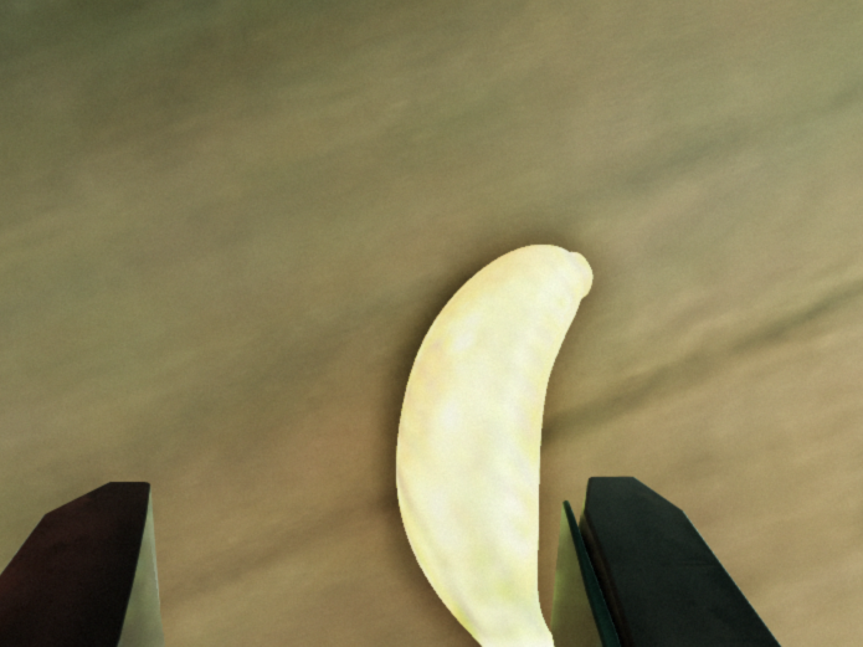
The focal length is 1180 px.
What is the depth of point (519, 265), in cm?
19.4
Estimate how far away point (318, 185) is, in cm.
20.8
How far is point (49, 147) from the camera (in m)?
0.21
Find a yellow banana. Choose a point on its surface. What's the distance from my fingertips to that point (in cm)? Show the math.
Where the fingertips would meet: pixel (356, 550), depth ≈ 14.6 cm
Yellow banana: pixel (491, 588), depth ≈ 19.1 cm
Ahead = object depth - fingertip depth = 19.1 - 14.6 = 4.5 cm
Right of the fingertips ≈ 2.3 cm
Down from the fingertips ≈ 1.8 cm
Total distance = √(ahead² + right² + down²) = √(4.5² + 2.3² + 1.8²) = 5.4 cm
